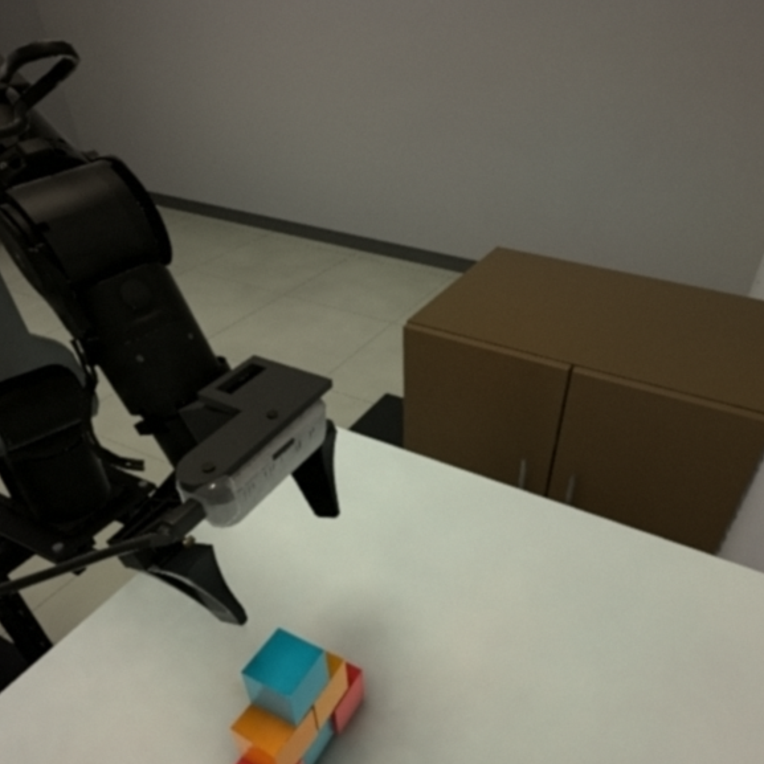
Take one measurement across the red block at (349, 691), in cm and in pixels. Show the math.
Physical size ≈ 5.5 cm
Edge pixels: (338, 734), (357, 667)
Apparent size = √((357 - 338)² + (734 - 667)²) = 70 px
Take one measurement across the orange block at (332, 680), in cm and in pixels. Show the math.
Physical size ≈ 5.3 cm
Edge pixels: (322, 725), (339, 656)
Apparent size = √((339 - 322)² + (725 - 656)²) = 71 px
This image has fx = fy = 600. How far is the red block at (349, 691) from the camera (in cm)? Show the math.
Distance from the camera = focal length × physical size / apparent size = 600 × 5.5 / 70 = 47.1 cm
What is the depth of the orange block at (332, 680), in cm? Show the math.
Distance from the camera = focal length × physical size / apparent size = 600 × 5.3 / 71 = 44.8 cm
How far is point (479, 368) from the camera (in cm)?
113.3
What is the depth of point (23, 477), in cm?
55.8
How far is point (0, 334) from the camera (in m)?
0.497
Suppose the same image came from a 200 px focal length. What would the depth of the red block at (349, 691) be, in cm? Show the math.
Distance from the camera = focal length × physical size / apparent size = 200 × 5.5 / 70 = 15.7 cm
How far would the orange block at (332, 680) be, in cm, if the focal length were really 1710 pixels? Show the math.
Distance from the camera = focal length × physical size / apparent size = 1710 × 5.3 / 71 = 127.6 cm
